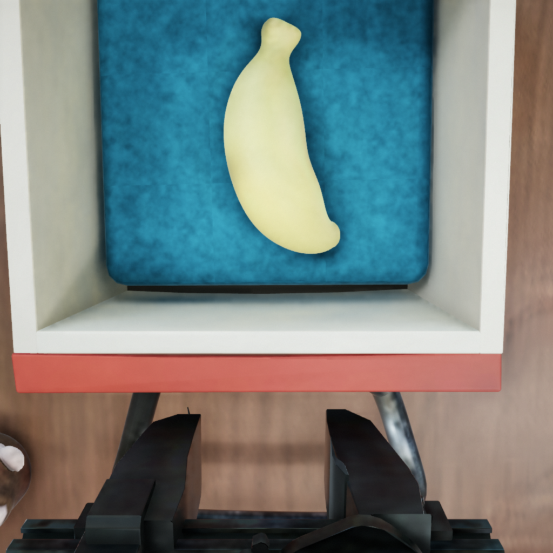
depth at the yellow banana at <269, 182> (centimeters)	14.8
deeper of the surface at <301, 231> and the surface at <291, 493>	surface at <291, 493>
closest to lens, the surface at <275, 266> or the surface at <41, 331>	surface at <41, 331>
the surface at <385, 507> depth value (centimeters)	11.3
